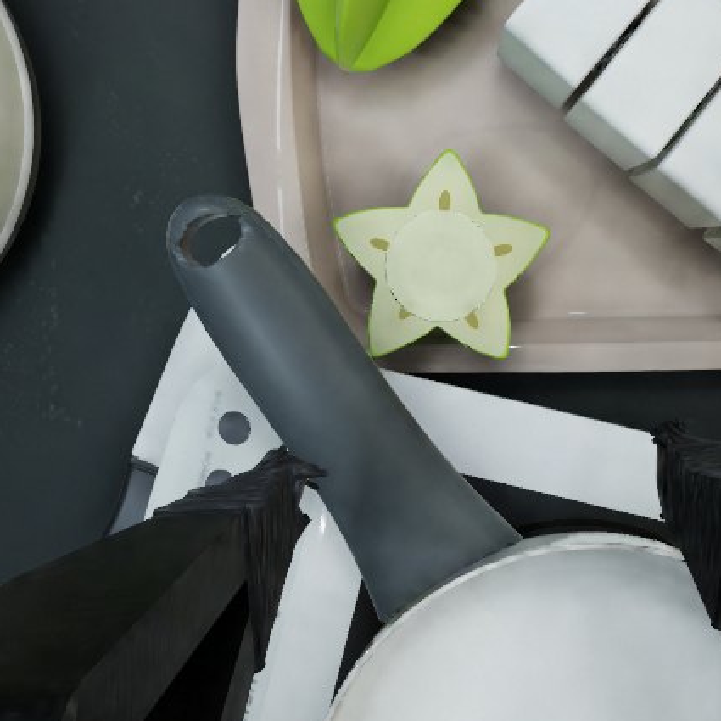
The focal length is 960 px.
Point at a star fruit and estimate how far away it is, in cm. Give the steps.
Position in the image: (447, 272)
Edge pixels: (425, 175), (476, 350)
Apparent size = √((476 - 425)² + (350 - 175)²) = 182 px
Actual size ≈ 4.2 cm
Depth = focal length × actual size / apparent size = 960 × 4.2 / 182 = 22.2 cm
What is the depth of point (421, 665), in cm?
22.1
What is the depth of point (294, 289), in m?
0.18
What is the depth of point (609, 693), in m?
0.23
